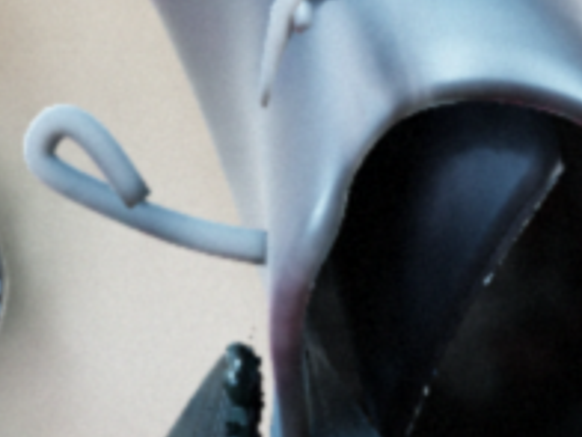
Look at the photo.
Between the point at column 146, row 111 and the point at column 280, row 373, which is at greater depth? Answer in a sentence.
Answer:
Of the point at column 146, row 111 and the point at column 280, row 373, the one with the larger depth is the point at column 146, row 111.
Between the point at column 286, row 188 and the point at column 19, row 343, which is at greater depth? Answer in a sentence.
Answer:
Of the point at column 286, row 188 and the point at column 19, row 343, the one with the larger depth is the point at column 19, row 343.
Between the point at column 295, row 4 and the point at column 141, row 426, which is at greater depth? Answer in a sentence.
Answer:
Of the point at column 295, row 4 and the point at column 141, row 426, the one with the larger depth is the point at column 141, row 426.
